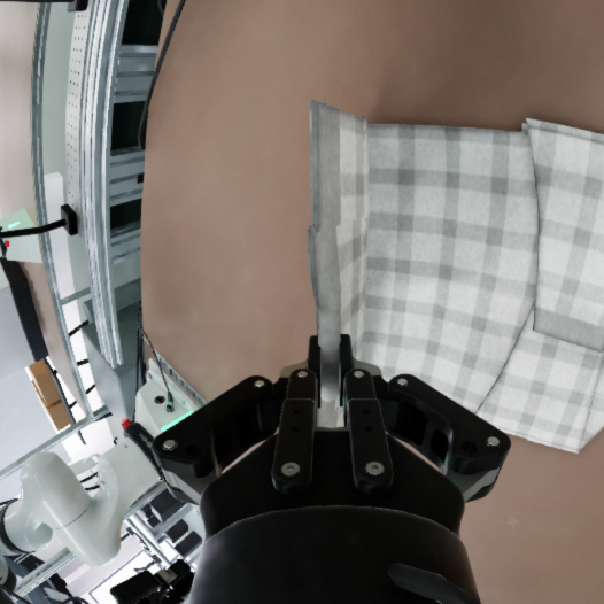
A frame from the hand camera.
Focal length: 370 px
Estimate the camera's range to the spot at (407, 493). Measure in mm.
99
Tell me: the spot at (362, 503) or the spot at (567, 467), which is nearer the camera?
spot at (362, 503)
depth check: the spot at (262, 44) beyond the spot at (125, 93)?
No
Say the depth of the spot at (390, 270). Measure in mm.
326
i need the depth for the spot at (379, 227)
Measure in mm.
314
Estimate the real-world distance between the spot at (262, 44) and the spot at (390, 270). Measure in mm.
279
